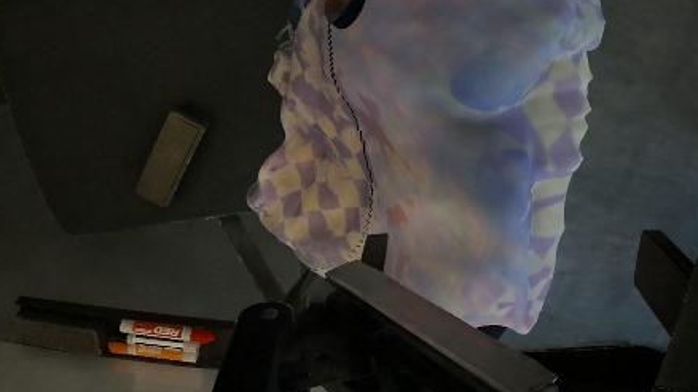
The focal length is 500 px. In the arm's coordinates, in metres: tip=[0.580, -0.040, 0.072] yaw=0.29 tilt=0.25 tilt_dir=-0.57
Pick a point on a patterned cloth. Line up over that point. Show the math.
Patterned cloth: at (431, 75)
Spot straight below the gripper: (496, 211)
Error right in the picture ~ -0.025 m
Error up in the picture ~ 0.056 m
Picture right, in the arm's axes = (cos(yaw), sin(yaw)) = (cos(0.29), sin(0.29)) = (0.958, 0.286)
Picture up, in the arm's axes = (-sin(yaw), cos(yaw)) = (-0.286, 0.958)
Move = error right * picture right + error up * picture up = -0.025 * (0.958, 0.286) + 0.056 * (-0.286, 0.958) = (-0.040, 0.046) m
Target = tip + move = (0.580, -0.040) + (-0.040, 0.046) = (0.540, 0.006) m
Distance to move = sqrt((-0.040)**2 + 0.046**2) = 0.061 m
Already lined up (within 0.02 m)? 0.061 >= 0.02, so no
